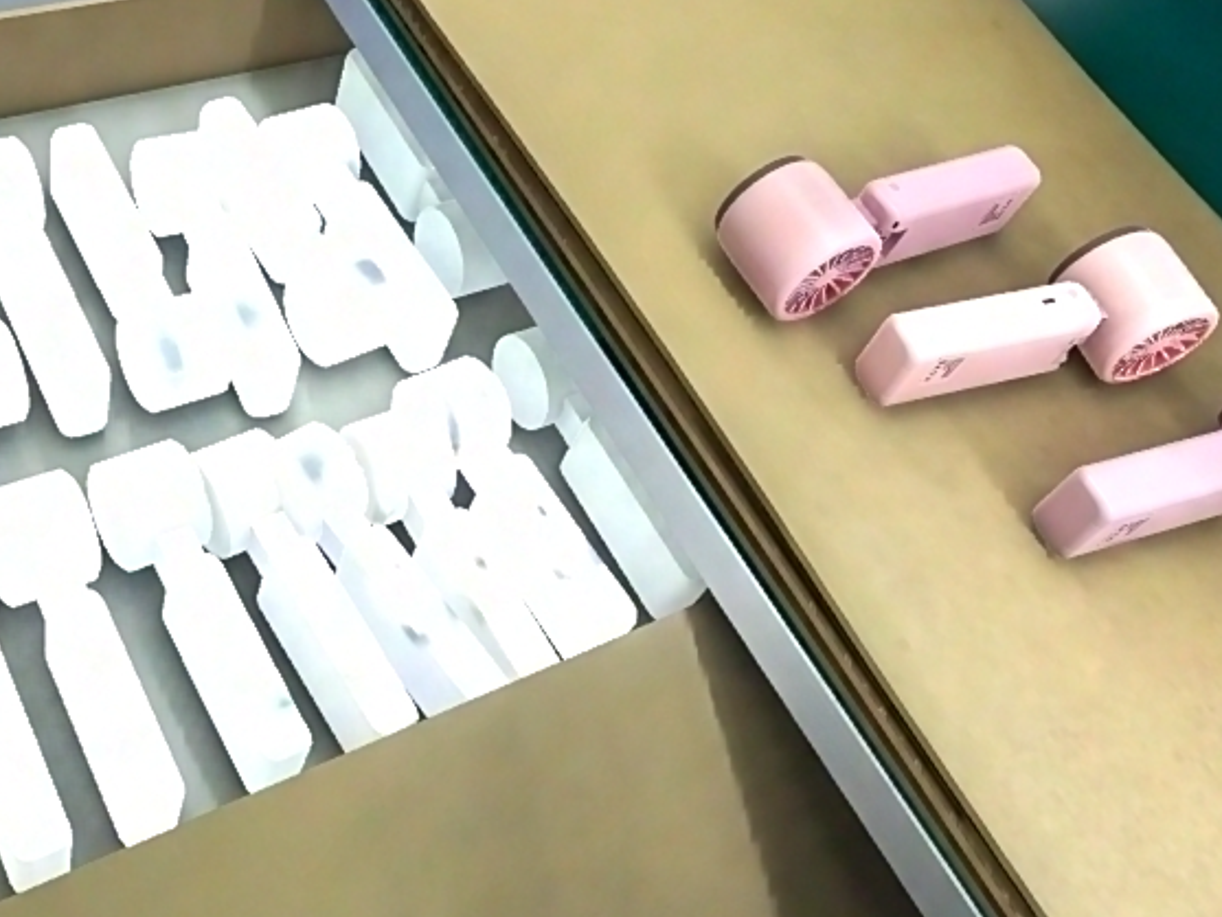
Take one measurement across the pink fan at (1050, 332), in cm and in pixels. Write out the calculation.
True size ≈ 16.8 cm
Edge pixels: (873, 401), (1193, 278)
Apparent size = √((1193 − 873)² + (401 − 278)²) = 343 px
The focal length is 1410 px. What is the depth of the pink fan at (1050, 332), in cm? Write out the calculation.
Distance = focal length × true size / apparent size = 1410 × 16.8 / 343 = 69.1 cm
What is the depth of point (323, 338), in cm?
78.0
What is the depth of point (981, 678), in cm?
59.4
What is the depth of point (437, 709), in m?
0.687
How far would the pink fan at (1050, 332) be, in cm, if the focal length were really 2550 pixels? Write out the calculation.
Distance = focal length × true size / apparent size = 2550 × 16.8 / 343 = 124.9 cm
